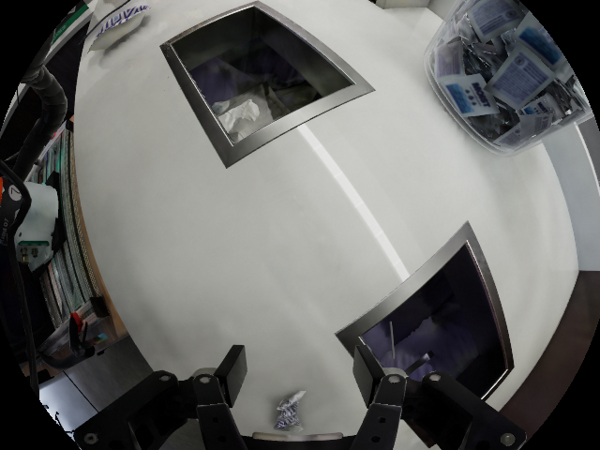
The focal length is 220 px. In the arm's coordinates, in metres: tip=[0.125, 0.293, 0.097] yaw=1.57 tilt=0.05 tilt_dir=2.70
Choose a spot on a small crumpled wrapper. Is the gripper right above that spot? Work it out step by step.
Small crumpled wrapper: at (291, 411)
Spot straight below the gripper: (298, 326)
Error right in the image ~ -0.007 m
Error up in the image ~ -0.089 m
Image right, in the arm's axes = (cos(yaw), sin(yaw)) = (cos(1.57), sin(1.57)) = (0.001, 1.000)
Image up, in the arm's axes = (-sin(yaw), cos(yaw)) = (-1.000, 0.001)
Move = error right * image right + error up * image up = -0.007 * (0.001, 1.000) + (-0.089) * (-1.000, 0.001) = (0.089, -0.007) m
New position = tip + move = (0.125, 0.293) + (0.089, -0.007) = (0.214, 0.286) m
Distance to move = sqrt(0.089**2 + (-0.007)**2) = 0.089 m
Lined up (within 0.02 m)? 0.089 >= 0.02, so no
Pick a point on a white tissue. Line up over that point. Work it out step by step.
White tissue: at (242, 112)
Spot straight below the gripper: (298, 326)
Error right in the image ~ -0.112 m
Error up in the image ~ 0.340 m
Image right, in the arm's axes = (cos(yaw), sin(yaw)) = (cos(1.57), sin(1.57)) = (0.001, 1.000)
Image up, in the arm's axes = (-sin(yaw), cos(yaw)) = (-1.000, 0.001)
Move = error right * image right + error up * image up = -0.112 * (0.001, 1.000) + 0.340 * (-1.000, 0.001) = (-0.340, -0.112) m
New position = tip + move = (0.125, 0.293) + (-0.340, -0.112) = (-0.215, 0.181) m
Distance to move = sqrt((-0.340)**2 + (-0.112)**2) = 0.358 m
Lined up before the move (within 0.02 m)? 0.358 >= 0.02, so no
